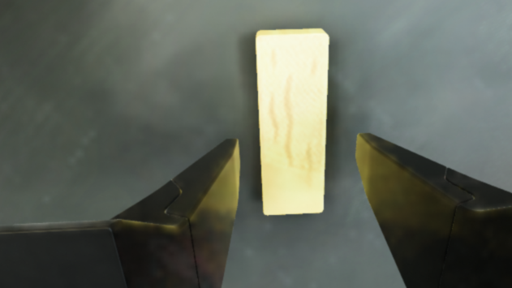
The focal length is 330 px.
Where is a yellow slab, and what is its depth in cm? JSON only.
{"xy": [290, 192], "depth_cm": 13.5}
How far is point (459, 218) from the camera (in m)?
0.061
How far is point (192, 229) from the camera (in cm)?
6.2
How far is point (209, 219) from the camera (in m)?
0.073
